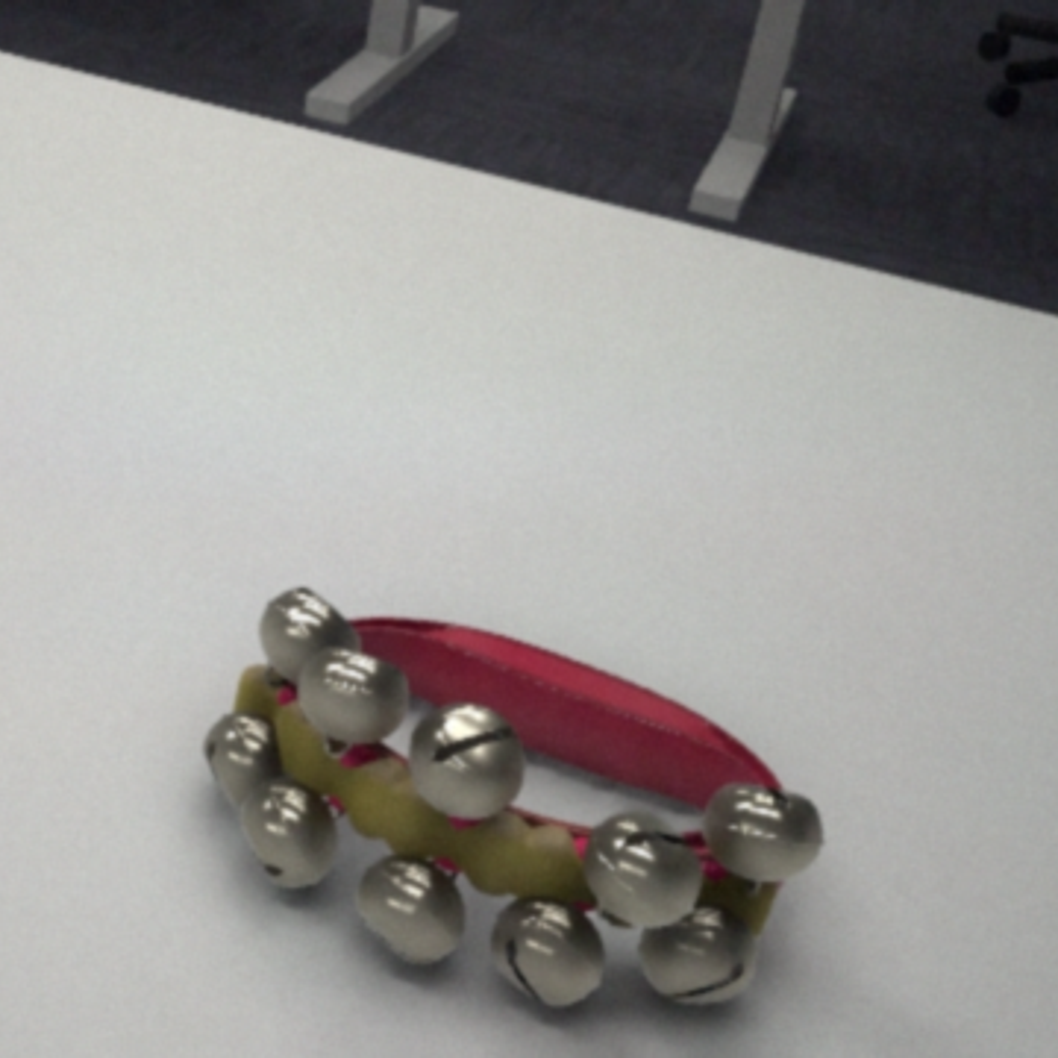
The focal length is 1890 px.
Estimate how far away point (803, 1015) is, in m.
0.322
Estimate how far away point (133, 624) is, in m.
0.397
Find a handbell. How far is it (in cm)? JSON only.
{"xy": [283, 780], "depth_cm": 33.1}
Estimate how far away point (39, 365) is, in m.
0.491
